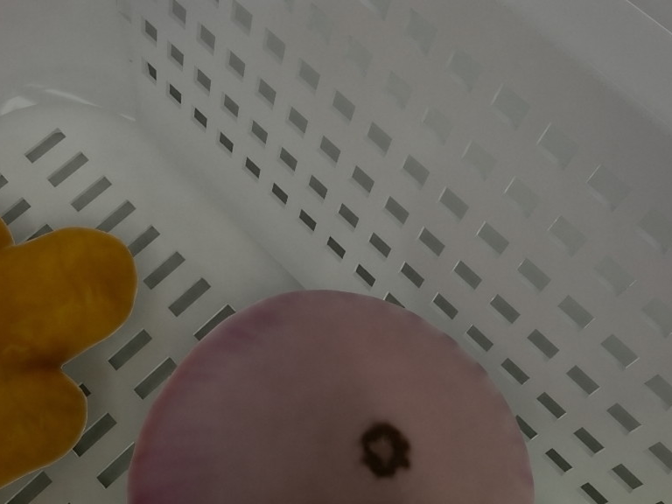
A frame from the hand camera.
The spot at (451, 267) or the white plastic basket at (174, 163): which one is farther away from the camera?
white plastic basket at (174, 163)
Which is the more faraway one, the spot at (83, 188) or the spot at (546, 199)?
spot at (83, 188)
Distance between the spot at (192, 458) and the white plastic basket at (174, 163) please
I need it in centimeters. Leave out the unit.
10.5
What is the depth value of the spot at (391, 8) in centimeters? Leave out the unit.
13.5
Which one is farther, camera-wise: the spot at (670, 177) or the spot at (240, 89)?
spot at (240, 89)
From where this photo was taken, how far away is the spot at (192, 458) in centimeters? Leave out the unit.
13.7
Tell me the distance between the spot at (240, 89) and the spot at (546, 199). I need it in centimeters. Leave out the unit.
7.9
